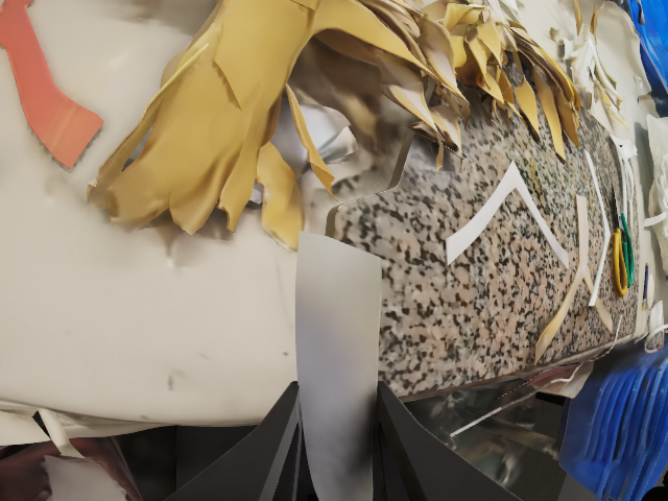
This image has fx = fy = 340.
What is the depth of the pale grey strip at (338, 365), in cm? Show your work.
Actual size ≈ 2.7 cm
Opposite edges: (296, 365), (377, 365)
Size in pixels = 377 − 296 = 81 px
Depth = focal length × actual size / size in pixels = 340 × 2.7 / 81 = 11.3 cm
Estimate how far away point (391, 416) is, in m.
0.09
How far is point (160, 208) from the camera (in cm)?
16.3
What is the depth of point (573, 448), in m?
0.64
